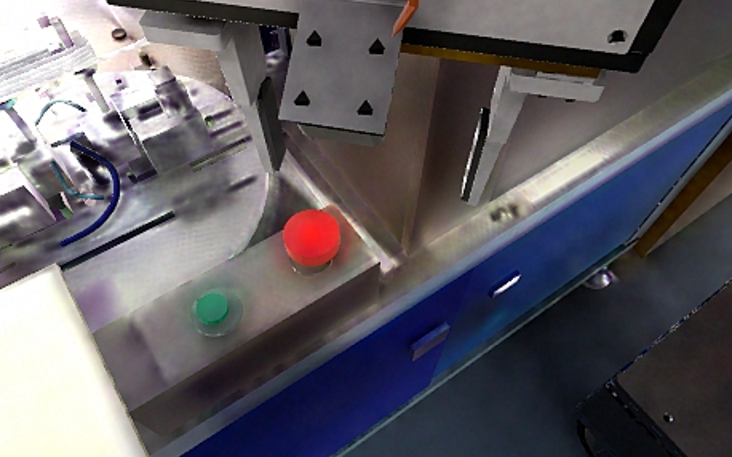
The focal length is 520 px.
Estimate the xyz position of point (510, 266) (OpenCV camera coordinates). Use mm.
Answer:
(166, 43, 597)

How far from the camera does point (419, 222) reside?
39.7cm

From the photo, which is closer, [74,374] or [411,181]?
[74,374]

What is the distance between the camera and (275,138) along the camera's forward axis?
22.3cm

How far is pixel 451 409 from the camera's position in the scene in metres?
0.92

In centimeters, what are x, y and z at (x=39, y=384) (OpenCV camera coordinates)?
(-15.0, 7.1, 23.8)

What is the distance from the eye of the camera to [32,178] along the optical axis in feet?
1.19

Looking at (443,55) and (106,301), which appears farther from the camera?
(106,301)

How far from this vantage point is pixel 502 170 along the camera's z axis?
1.412ft

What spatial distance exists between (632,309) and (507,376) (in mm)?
301

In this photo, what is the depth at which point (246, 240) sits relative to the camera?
387 mm

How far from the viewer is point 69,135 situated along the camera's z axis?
435 millimetres

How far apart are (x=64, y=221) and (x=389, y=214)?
24.7 cm

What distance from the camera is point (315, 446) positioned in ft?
2.21

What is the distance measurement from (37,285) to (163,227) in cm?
12.6

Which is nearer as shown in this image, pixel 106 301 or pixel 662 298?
pixel 106 301

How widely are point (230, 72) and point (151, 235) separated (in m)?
0.23
